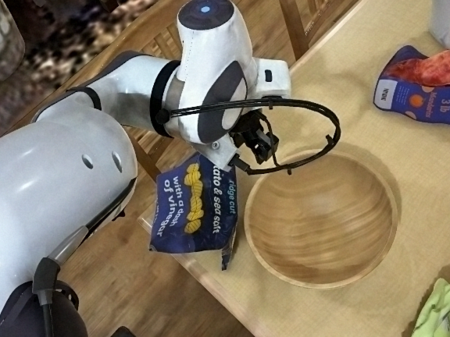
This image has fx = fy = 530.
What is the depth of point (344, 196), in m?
1.077
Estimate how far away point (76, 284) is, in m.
2.043
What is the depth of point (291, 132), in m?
1.219
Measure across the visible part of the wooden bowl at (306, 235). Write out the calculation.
True size ~ 27.2 cm
Opposite edges: (250, 249), (394, 198)
Apparent size = sqrt((394 - 250)**2 + (249 - 198)**2) = 153 px
